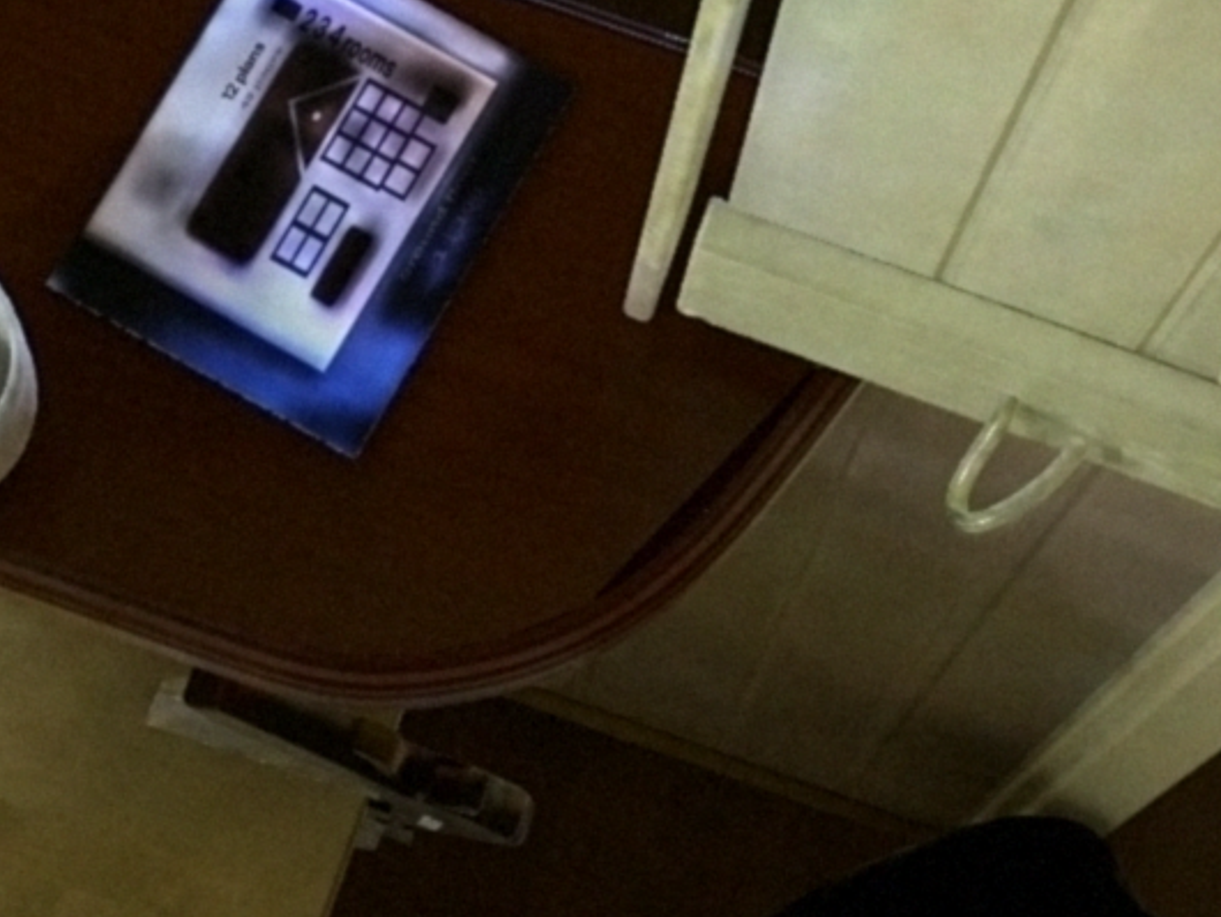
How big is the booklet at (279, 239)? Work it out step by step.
Real size ≈ 16.2 cm
Edges: (200, 372), (422, 0)
Size in pixels = sqrt((422 - 200)^2 + (372 - 0)^2) = 433 px
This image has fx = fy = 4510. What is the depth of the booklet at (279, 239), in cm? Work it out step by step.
Depth = focal length * real size / size in pixels = 4510 * 16.2 / 433 = 168.7 cm
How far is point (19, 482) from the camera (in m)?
1.625
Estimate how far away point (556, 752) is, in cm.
269.0
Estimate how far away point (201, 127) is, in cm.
165.2
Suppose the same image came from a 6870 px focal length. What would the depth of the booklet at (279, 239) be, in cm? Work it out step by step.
Depth = focal length * real size / size in pixels = 6870 * 16.2 / 433 = 257.0 cm
